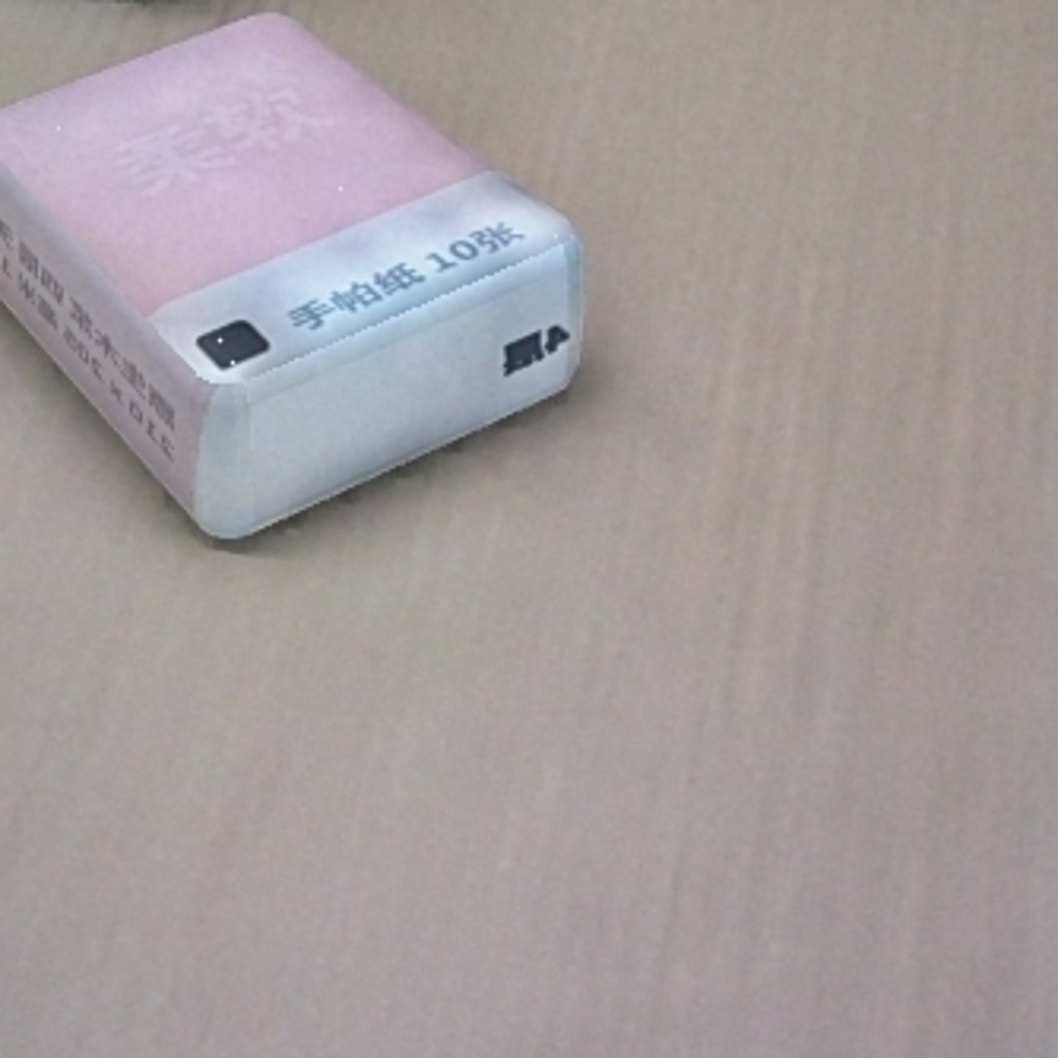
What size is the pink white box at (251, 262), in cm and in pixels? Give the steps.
Real size ≈ 6.4 cm
Opposite edges: (50, 355), (481, 157)
Size in pixels = √((481 - 50)² + (355 - 157)²) = 474 px
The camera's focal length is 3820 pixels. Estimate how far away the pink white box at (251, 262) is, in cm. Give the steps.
Depth = focal length × real size / size in pixels = 3820 × 6.4 / 474 = 51.6 cm
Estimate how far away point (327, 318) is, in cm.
49.1
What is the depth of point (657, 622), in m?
0.484
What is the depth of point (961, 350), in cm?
53.3
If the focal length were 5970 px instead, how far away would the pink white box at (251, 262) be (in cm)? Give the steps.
Depth = focal length × real size / size in pixels = 5970 × 6.4 / 474 = 80.6 cm
